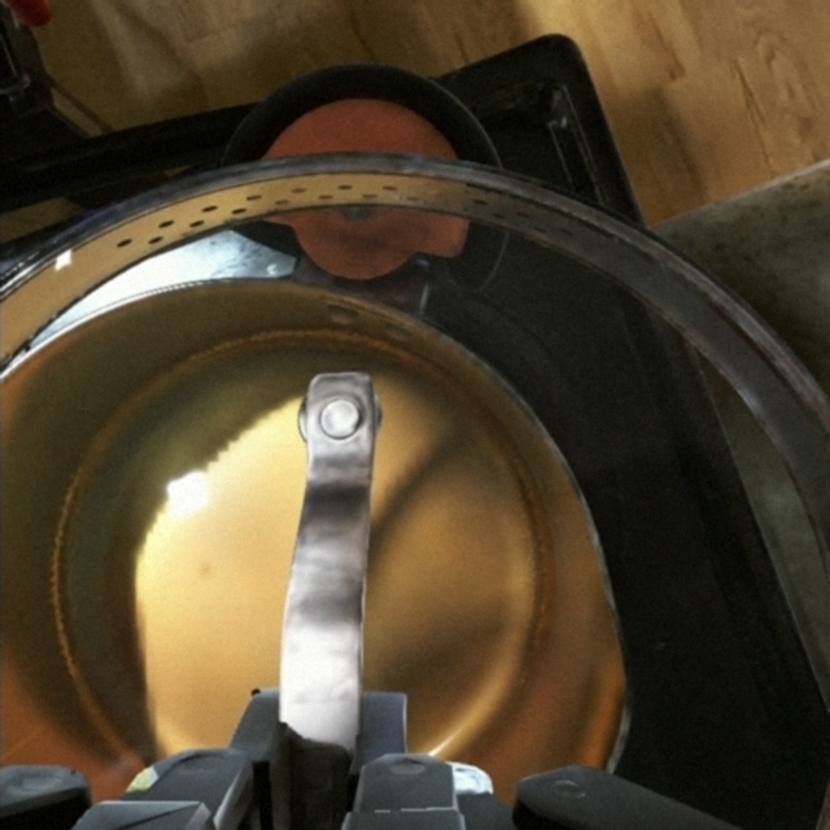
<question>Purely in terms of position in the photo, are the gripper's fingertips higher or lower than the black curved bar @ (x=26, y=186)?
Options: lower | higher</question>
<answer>lower</answer>
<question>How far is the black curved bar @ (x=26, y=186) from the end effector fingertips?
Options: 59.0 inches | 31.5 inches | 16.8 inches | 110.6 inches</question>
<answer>16.8 inches</answer>
